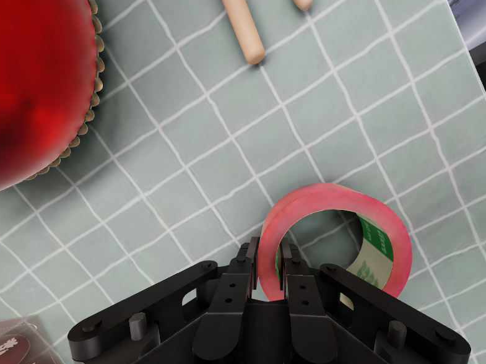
[INFO] TCP correction for the wooden drumstick at pixel (251, 35) (centimetres; use signs: + is right and up): [-1.3, 15.4]
[INFO] the wooden drumstick at pixel (251, 35) distance from viewpoint (centimetres): 13.7
